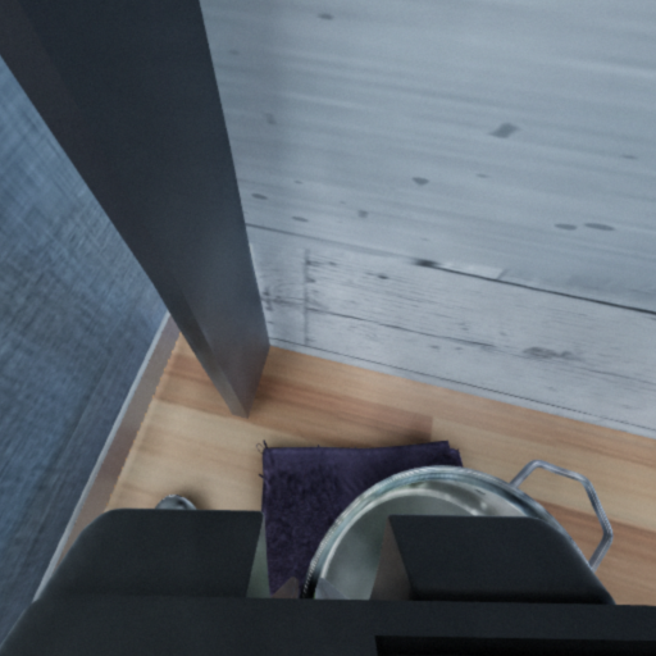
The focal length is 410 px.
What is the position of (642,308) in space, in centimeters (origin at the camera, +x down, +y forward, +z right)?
(-0.7, 13.7, 10.0)

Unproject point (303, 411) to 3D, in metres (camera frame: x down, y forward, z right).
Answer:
(0.048, 0.239, -0.015)

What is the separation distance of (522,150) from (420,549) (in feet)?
0.287

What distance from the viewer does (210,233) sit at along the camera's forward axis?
0.353ft

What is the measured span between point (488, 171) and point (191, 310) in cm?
8.2

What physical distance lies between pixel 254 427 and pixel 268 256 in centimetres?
11.4

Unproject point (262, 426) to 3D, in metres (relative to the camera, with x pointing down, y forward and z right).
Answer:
(0.055, 0.235, -0.038)

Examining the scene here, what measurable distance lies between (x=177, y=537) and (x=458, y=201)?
10.3 cm

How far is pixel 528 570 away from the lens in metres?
0.043

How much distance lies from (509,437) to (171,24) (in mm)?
242

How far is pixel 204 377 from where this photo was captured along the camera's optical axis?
0.802ft

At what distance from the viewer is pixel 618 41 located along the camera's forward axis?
71 millimetres

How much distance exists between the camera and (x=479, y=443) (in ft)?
0.777

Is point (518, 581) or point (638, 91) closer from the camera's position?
point (518, 581)

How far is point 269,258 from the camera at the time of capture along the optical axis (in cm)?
16.1

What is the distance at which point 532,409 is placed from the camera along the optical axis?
0.246m

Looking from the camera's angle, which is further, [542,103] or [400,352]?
[400,352]

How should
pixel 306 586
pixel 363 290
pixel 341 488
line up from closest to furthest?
pixel 306 586 < pixel 363 290 < pixel 341 488

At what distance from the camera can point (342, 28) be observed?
7.7cm

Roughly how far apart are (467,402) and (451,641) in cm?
22.2

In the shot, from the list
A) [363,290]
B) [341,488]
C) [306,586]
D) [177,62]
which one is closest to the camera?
[177,62]

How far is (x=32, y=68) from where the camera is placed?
4.5cm
